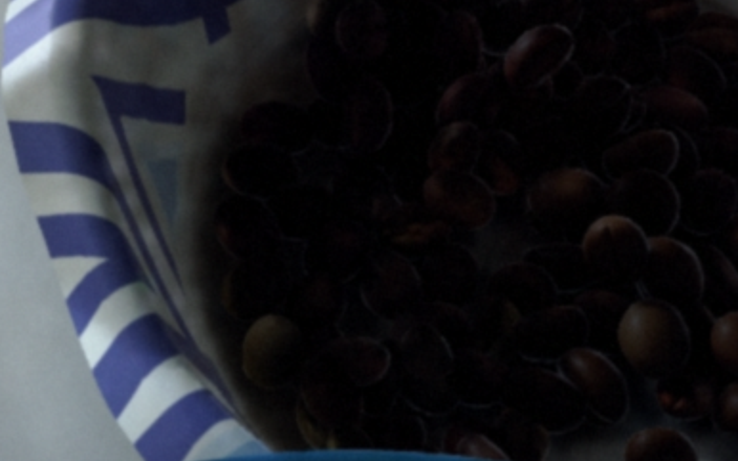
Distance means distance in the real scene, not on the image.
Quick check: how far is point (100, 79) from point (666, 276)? 7.6cm
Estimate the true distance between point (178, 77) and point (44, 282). 3.0cm
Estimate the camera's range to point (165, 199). 32.3cm
